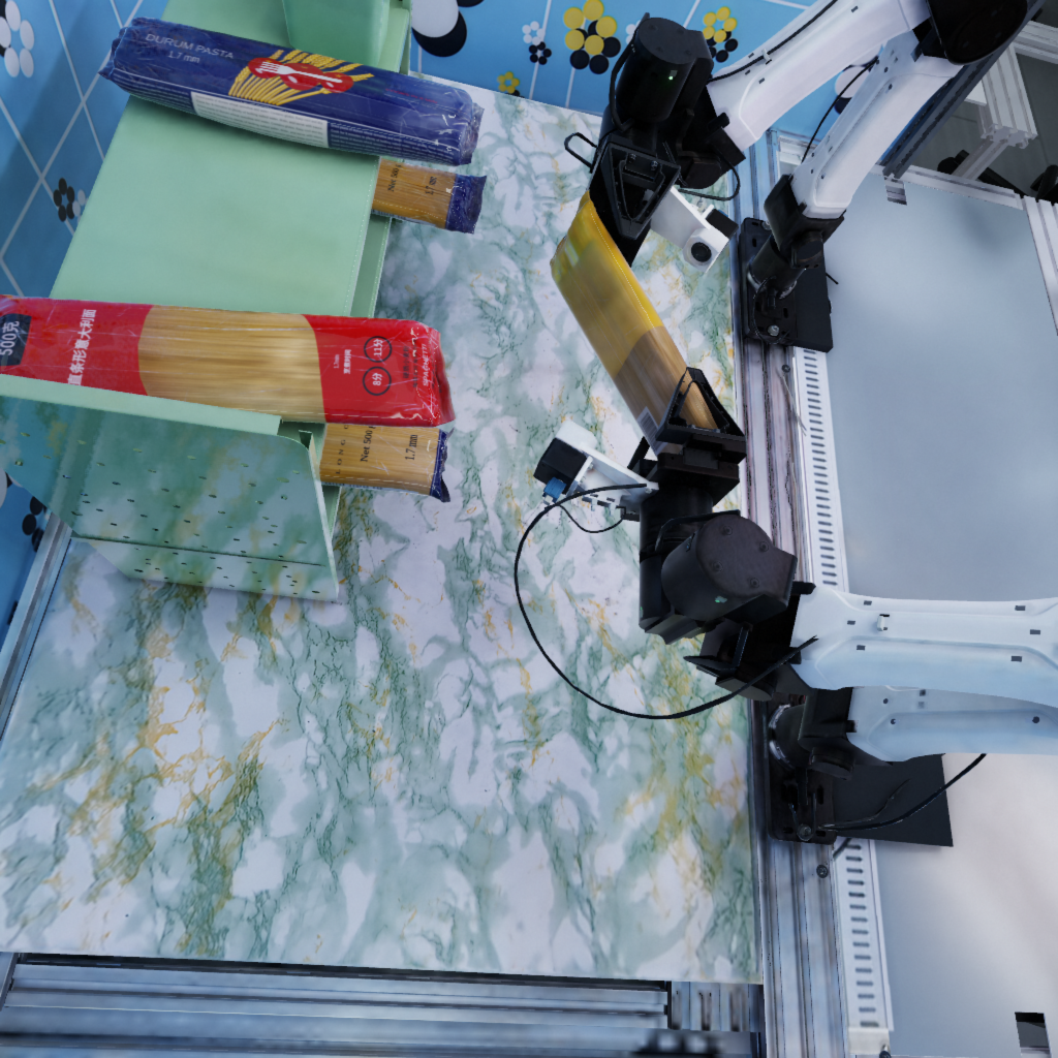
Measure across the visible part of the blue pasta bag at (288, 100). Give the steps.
True span ≈ 7.2 cm
Edges: (280, 138), (300, 50)
Span in the image = √((300 − 280)² + (138 − 50)²) = 90 px
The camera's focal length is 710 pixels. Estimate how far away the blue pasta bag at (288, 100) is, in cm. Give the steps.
Distance from the camera = focal length × true span / span in the image = 710 × 7.2 / 90 = 56.8 cm
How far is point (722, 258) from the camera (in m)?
0.998
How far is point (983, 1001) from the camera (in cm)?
70.2
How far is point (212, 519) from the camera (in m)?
0.519
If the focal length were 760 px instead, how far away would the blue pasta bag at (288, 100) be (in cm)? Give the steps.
Distance from the camera = focal length × true span / span in the image = 760 × 7.2 / 90 = 60.8 cm
